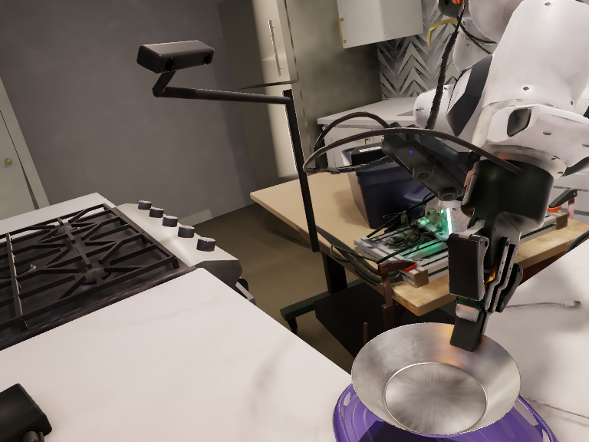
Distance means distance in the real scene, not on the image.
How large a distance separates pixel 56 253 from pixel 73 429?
29.43 inches

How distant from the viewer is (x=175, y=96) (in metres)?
0.803

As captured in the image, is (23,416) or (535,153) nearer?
(535,153)

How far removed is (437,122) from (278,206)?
0.875 metres

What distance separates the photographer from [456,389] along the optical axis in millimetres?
380

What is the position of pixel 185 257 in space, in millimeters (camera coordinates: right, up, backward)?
(-239, -80, -977)

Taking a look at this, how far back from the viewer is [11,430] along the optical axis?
0.514 m

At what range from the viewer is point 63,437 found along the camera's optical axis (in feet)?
1.733

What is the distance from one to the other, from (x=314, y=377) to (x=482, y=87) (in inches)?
15.17

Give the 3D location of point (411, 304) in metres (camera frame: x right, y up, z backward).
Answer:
(0.266, -0.190, -1.009)

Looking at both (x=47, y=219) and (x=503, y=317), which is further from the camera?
(x=47, y=219)

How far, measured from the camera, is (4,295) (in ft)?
3.153

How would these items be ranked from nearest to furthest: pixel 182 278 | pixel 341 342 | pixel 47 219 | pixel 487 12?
pixel 487 12 → pixel 182 278 → pixel 47 219 → pixel 341 342

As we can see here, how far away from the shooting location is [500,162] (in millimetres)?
384

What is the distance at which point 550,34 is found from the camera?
409mm

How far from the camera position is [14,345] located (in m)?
0.757

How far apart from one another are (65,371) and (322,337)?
63.81 inches
